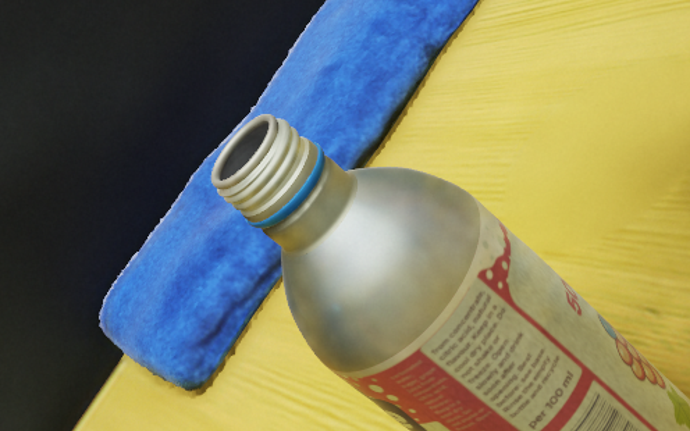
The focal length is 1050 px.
- The surface at [672, 231] or the bottle seen at [358, 285], farther from camera?
- Between the bottle seen at [358, 285] and the surface at [672, 231], the one that lies farther from the camera is the surface at [672, 231].
- how far apart the surface at [672, 231] and the bottle seen at [358, 285]
In cm, please.
- The distance separating the surface at [672, 231] and the bottle seen at [358, 285] is roughly 21.0 centimeters.
- Do you think the surface at [519, 430] or the surface at [142, 117] is closer to the camera?
- Comparing how far the surface at [519, 430] and the surface at [142, 117] are from the camera, the nearer is the surface at [519, 430].
- Checking: how far is the surface at [113, 331] from my camera right now? In cm, please.
- In this image, the depth of the surface at [113, 331] is roughly 74.6 centimeters.
